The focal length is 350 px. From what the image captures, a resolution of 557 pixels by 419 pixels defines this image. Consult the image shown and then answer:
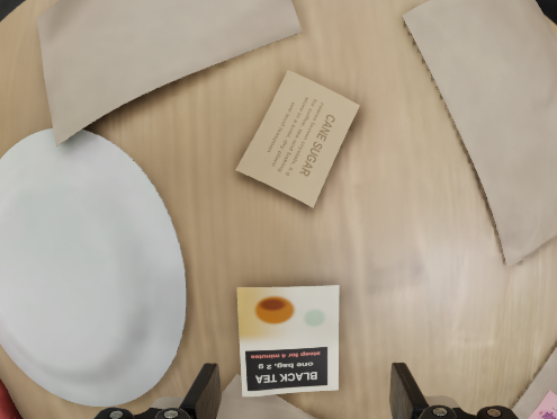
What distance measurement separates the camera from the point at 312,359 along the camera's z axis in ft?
0.612

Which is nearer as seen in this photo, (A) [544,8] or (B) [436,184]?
(B) [436,184]

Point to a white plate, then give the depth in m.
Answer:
[110,260], 0.185 m

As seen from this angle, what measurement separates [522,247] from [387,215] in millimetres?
88

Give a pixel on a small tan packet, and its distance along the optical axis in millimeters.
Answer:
[316, 125], 180 millimeters

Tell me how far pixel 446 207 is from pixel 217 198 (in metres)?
0.127

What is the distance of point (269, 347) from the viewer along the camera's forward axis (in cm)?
18.7

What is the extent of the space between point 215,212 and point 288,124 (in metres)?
0.061

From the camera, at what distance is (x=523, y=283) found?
0.180m

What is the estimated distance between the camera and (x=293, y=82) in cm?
18.0

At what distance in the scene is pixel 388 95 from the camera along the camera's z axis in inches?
7.15

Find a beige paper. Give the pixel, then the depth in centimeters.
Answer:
[205,3], 18.3 centimeters

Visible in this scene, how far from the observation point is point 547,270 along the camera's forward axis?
7.03 inches

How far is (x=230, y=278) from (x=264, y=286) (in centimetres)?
2.0

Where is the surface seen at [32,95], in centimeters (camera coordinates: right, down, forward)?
(-17.1, -8.1, 19.6)

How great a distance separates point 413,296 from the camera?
0.609 ft

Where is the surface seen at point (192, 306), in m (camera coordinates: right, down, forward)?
(-0.050, 0.055, 0.194)

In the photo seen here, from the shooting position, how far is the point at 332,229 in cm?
18.7

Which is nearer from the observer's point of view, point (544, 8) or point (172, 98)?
point (172, 98)
